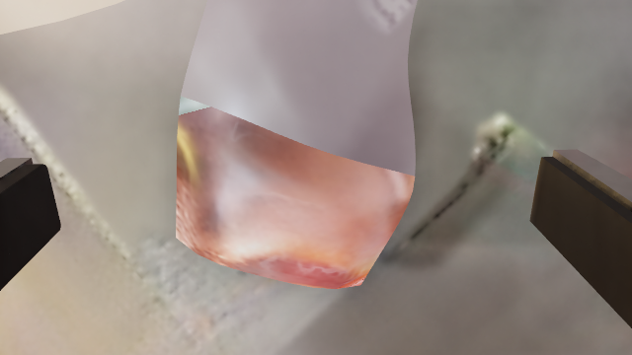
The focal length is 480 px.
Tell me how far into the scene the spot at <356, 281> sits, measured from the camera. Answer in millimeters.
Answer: 152 mm.
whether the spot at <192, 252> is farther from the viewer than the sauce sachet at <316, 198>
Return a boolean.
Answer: True
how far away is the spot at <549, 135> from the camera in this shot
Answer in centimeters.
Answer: 17.5 cm.
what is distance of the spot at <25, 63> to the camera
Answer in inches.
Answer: 6.8 in.
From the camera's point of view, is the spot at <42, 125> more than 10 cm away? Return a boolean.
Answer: True
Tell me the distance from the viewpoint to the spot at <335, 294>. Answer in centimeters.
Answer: 17.2 cm.
